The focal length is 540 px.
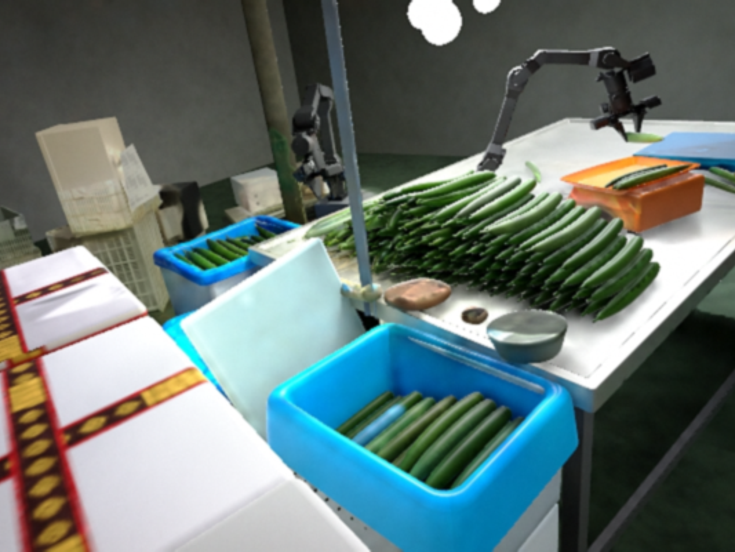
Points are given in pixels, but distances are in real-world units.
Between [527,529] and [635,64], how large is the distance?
4.360 ft

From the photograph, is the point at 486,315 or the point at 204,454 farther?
the point at 486,315

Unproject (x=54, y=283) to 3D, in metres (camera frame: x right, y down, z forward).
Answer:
(-0.571, 0.014, 0.961)

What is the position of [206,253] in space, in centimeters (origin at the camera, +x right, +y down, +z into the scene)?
(-54.2, -7.6, 178.9)

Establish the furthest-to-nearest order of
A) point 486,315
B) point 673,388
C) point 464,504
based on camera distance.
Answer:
point 673,388, point 486,315, point 464,504

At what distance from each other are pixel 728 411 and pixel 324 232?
1.52 meters

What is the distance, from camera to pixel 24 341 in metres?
0.76

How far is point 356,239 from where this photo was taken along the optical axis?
3.855 ft

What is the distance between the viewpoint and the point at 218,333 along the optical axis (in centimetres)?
109.9

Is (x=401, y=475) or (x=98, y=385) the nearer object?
(x=98, y=385)

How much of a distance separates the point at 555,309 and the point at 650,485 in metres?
0.69

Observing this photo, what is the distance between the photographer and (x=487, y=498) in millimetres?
728

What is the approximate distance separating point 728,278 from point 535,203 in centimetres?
209.0

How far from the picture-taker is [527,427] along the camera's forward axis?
0.82m

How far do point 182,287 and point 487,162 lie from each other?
3.542 ft

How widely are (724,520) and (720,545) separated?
9.2 centimetres

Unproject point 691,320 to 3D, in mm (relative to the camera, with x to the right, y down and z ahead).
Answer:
(1432, 198, 2452)

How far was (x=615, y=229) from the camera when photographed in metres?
1.17

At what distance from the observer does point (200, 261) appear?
5.706ft

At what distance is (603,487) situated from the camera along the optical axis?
1681 mm

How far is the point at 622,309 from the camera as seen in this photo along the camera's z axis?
1066 mm

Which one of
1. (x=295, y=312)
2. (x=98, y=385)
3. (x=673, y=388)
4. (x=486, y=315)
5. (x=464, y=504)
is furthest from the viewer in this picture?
(x=673, y=388)

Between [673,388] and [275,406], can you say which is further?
[673,388]
